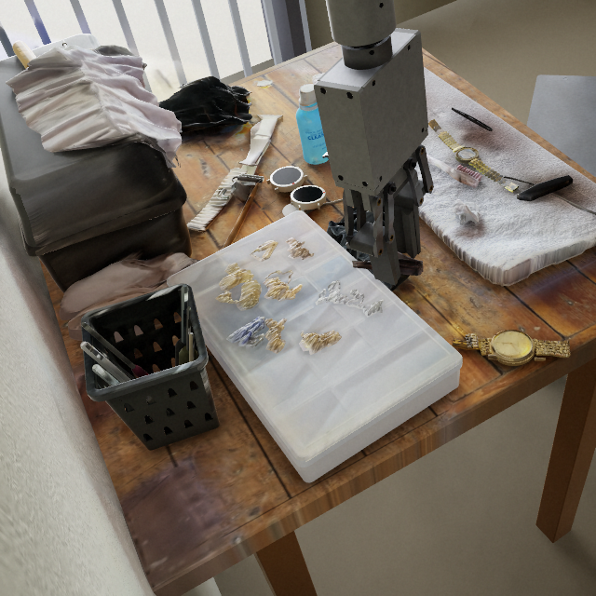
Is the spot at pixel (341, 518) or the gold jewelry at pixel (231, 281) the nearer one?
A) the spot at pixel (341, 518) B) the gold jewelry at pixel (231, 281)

B

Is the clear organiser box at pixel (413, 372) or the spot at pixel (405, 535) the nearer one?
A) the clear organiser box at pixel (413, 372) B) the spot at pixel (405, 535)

A

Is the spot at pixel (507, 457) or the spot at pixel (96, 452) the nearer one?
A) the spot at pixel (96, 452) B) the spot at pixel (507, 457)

A

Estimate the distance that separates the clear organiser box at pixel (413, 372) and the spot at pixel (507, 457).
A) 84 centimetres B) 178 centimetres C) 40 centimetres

A

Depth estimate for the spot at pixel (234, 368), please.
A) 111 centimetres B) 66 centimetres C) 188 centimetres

B

